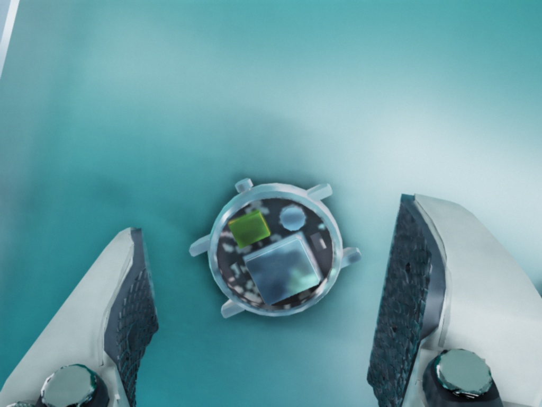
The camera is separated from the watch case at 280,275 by 14.4cm.
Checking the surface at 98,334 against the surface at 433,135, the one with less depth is the surface at 98,334.
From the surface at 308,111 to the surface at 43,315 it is 9.9cm.
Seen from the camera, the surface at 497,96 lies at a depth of 14.4cm.
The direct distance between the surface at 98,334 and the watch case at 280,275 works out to 5.9cm.
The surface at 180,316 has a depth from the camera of 15.9cm.
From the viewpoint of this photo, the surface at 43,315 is 16.0cm away.
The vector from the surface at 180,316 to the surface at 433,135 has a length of 9.0cm.
